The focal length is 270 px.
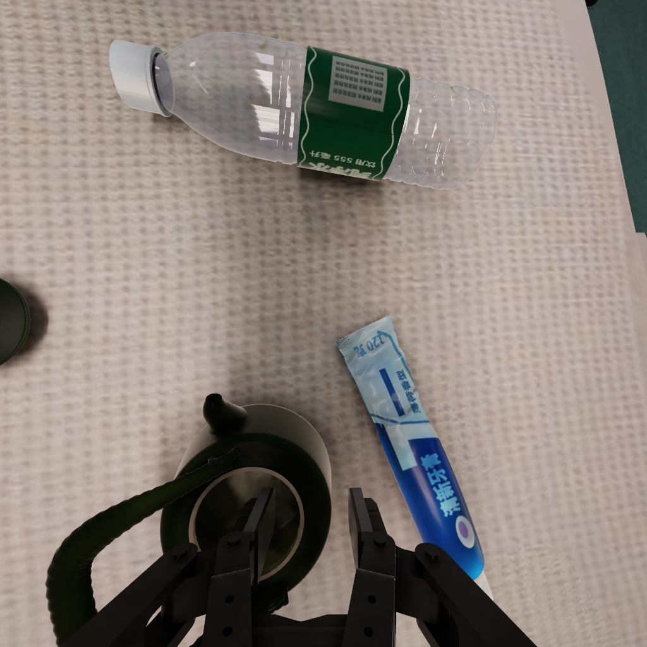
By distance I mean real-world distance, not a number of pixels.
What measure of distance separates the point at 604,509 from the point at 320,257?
31.9 cm

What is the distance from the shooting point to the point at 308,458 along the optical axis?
14.4cm

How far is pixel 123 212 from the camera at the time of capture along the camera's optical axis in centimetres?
18.9

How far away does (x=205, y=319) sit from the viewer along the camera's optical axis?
19.2 cm

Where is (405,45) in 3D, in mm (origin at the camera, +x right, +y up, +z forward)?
(70, 236, 228)

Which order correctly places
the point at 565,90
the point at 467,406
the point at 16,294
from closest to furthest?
the point at 16,294, the point at 467,406, the point at 565,90

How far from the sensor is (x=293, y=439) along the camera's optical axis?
0.490ft

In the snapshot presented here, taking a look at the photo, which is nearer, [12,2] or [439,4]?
[12,2]

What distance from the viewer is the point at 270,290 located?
0.200m

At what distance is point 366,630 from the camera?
0.231 feet

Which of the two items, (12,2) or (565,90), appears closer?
(12,2)

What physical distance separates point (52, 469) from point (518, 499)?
33.8 cm

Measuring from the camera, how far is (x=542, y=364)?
8.97 inches

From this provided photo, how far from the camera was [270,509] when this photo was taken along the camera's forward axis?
0.449 ft

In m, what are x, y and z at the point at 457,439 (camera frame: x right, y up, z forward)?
(0.106, -0.092, 0.213)

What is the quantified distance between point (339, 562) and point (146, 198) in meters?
0.296

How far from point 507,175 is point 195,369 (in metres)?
0.302
